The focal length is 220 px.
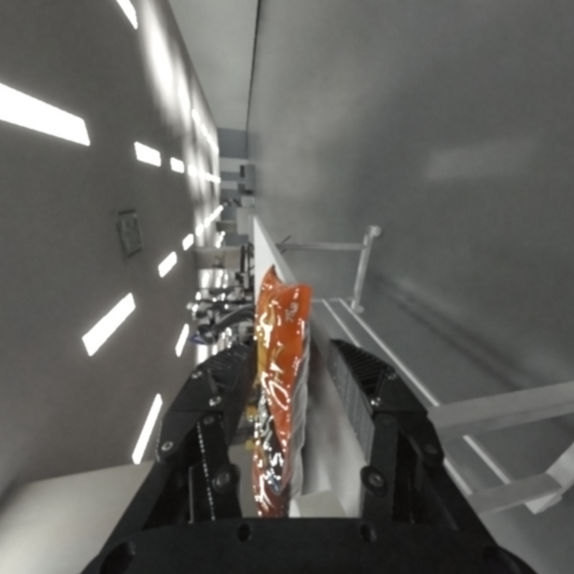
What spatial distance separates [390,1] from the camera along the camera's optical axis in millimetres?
1094

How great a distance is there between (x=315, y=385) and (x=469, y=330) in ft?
2.715

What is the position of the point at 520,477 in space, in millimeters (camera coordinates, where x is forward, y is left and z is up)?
(636, -692, -565)

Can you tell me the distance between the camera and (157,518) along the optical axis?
0.064 metres

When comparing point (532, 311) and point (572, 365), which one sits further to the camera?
point (532, 311)

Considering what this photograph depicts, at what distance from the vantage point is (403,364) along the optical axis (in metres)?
0.834

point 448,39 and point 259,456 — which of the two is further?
point 448,39

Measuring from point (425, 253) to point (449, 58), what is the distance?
2.366 feet

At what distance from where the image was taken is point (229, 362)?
0.129 meters

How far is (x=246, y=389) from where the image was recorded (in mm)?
133

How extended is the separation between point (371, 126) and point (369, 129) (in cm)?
2.0

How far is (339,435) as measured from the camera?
16.8 centimetres

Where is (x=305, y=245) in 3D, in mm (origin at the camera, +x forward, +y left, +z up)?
(1157, -101, 224)

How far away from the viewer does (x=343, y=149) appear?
165.7 cm

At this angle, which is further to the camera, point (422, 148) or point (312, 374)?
point (422, 148)

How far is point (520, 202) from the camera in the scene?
61.2 centimetres

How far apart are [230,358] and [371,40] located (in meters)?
1.946
